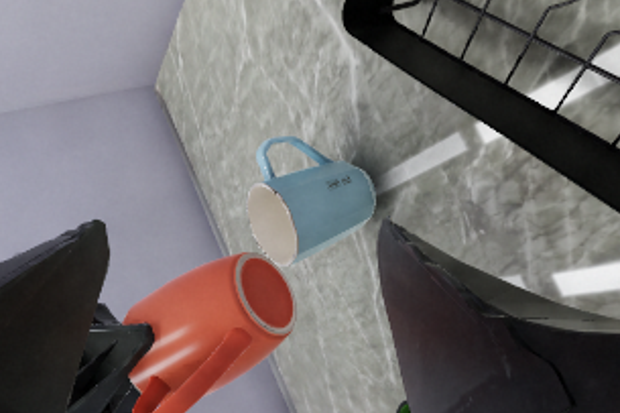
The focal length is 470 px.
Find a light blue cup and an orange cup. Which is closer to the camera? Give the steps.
Light blue cup: at (279, 220), depth ≈ 48.4 cm
Orange cup: at (192, 350), depth ≈ 28.1 cm
Comparison: 28.1 < 48.4
Answer: orange cup
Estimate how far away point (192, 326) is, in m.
0.279
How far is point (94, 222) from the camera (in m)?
0.140
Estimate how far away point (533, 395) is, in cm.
6.9
